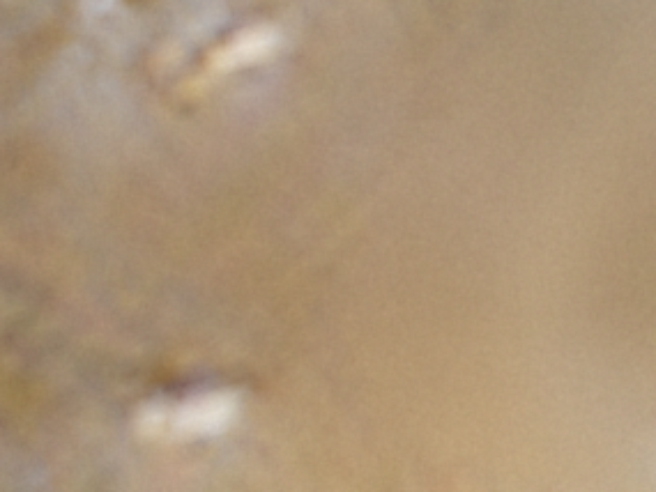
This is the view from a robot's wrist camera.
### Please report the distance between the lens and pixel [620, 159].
0.129 metres

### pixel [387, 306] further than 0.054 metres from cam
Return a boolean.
true

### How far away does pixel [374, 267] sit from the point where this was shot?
0.128 metres

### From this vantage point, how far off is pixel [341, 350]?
0.127 metres

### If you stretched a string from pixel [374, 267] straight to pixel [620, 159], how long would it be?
0.019 metres

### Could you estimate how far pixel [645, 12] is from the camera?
0.131 metres

